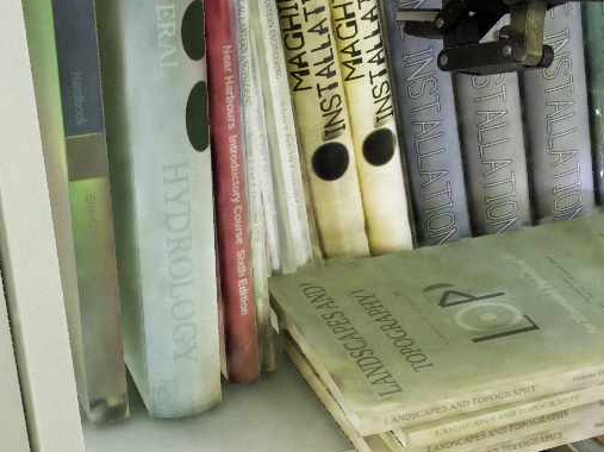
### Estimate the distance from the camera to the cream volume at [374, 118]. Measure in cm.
83.9 centimeters

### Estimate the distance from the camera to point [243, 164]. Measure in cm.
76.5 centimeters

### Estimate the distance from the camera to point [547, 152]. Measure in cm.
88.2 centimeters

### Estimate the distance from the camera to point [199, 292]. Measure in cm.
76.1 centimeters

